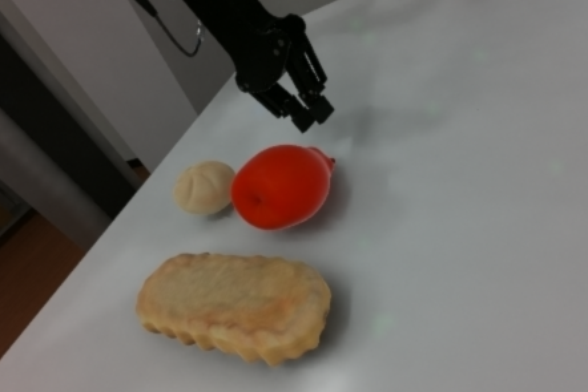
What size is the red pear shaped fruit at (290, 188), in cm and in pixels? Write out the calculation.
Real size ≈ 7.2 cm
Opposite edges: (234, 176), (326, 196)
Apparent size = √((326 - 234)² + (196 - 176)²) = 94 px
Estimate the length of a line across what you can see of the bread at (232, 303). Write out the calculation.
Real size ≈ 6.2 cm
Opposite edges: (224, 353), (241, 256)
Apparent size = √((241 - 224)² + (353 - 256)²) = 98 px
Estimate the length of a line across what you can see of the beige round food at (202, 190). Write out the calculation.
Real size ≈ 5.3 cm
Opposite edges: (198, 215), (209, 161)
Apparent size = √((209 - 198)² + (215 - 161)²) = 55 px
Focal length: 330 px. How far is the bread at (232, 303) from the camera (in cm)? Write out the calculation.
Distance = focal length × real size / apparent size = 330 × 6.2 / 98 = 20.9 cm
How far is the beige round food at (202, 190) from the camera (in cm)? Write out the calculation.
Distance = focal length × real size / apparent size = 330 × 5.3 / 55 = 31.8 cm
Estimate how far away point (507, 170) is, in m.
0.220
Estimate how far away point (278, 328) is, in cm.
17.2
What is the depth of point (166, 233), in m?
0.357
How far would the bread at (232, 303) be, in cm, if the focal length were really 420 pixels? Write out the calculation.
Distance = focal length × real size / apparent size = 420 × 6.2 / 98 = 26.6 cm
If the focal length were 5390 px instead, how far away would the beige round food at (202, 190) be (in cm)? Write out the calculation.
Distance = focal length × real size / apparent size = 5390 × 5.3 / 55 = 519.4 cm
